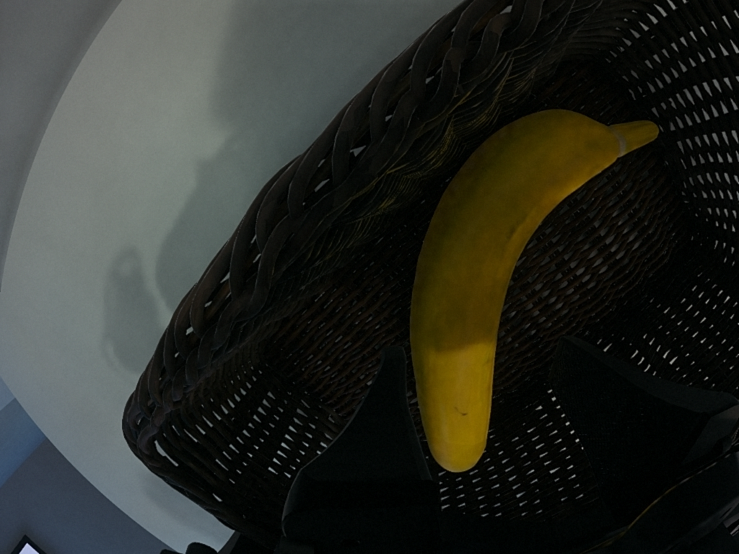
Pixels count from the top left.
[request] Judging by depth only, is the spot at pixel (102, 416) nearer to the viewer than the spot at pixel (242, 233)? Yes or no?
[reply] no
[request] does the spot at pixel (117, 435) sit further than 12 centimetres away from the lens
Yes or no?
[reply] yes
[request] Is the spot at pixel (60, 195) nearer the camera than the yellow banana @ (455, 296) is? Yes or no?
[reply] no
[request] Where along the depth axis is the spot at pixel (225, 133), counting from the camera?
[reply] approximately 16.1 centimetres
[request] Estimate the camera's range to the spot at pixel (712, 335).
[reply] approximately 11.1 centimetres
